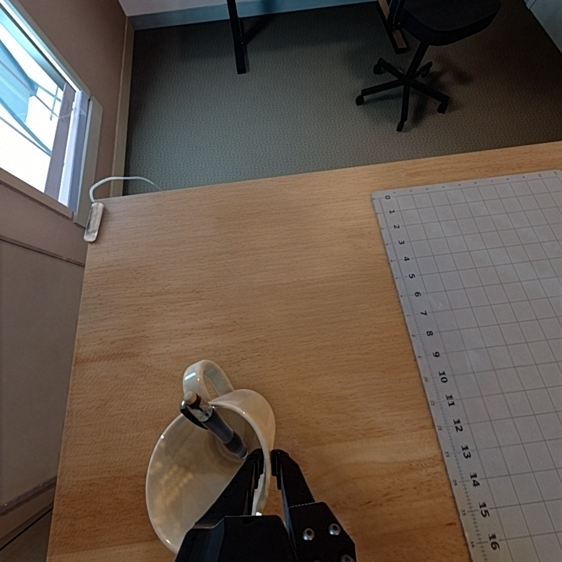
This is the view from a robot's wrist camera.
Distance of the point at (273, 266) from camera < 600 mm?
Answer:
Yep.
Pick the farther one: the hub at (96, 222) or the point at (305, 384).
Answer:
The hub at (96, 222).
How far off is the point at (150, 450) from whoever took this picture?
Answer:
236 mm.
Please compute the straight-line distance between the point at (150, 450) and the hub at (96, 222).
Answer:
319 mm.
